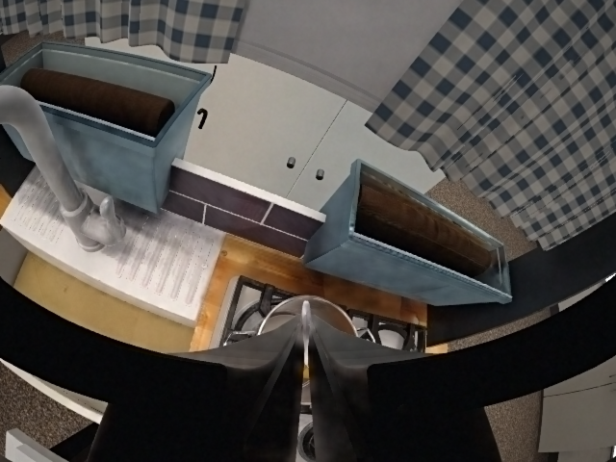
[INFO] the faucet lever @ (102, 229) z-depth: 8 inches
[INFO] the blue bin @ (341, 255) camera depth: 9 inches
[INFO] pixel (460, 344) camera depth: 42 inches
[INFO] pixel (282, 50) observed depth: 5 inches
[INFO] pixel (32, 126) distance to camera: 4 inches
